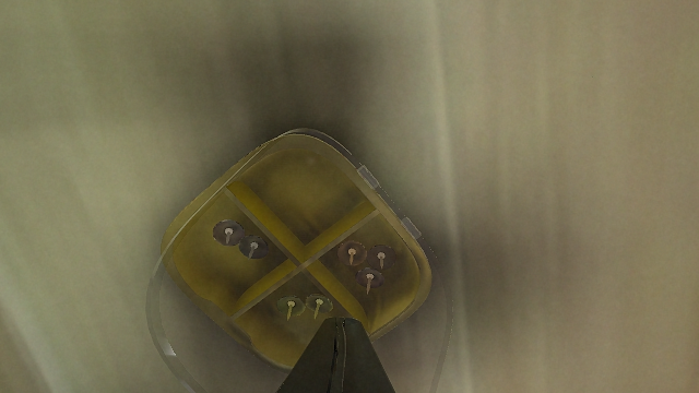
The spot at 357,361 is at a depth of 6 centimeters.
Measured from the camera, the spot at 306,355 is 6 centimeters away.
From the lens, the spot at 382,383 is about 6 centimeters away.
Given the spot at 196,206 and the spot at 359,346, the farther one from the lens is the spot at 196,206.
